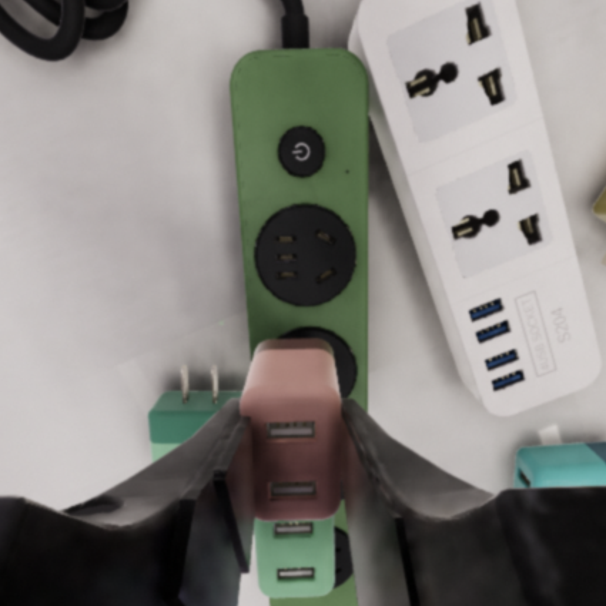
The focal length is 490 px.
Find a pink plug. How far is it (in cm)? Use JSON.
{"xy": [310, 399], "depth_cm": 12.5}
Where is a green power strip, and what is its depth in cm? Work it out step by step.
Location: (290, 245)
Endpoints: (239, 212), (367, 212)
Apparent size = 367 - 239 = 128 px
Physical size ≈ 4.5 cm
Depth = focal length × physical size / apparent size = 490 × 4.5 / 128 = 17.2 cm
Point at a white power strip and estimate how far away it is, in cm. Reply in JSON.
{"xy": [431, 66], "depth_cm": 15.9}
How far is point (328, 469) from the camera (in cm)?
13.2
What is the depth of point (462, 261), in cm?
17.9
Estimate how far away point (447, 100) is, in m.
0.162
